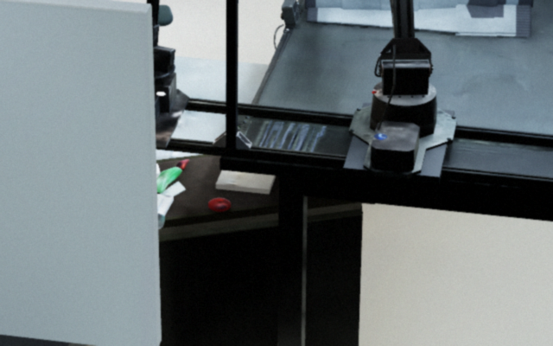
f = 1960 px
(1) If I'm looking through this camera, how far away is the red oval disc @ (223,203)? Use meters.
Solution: Close to 3.95 metres.
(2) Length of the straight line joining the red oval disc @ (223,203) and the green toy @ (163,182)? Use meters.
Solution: Estimated: 0.14 metres.
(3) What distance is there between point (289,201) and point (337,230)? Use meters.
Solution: They're about 0.19 metres apart.
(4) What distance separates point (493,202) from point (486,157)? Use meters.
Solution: Just about 0.09 metres.
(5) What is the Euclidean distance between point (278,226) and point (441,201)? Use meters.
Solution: roughly 0.33 metres
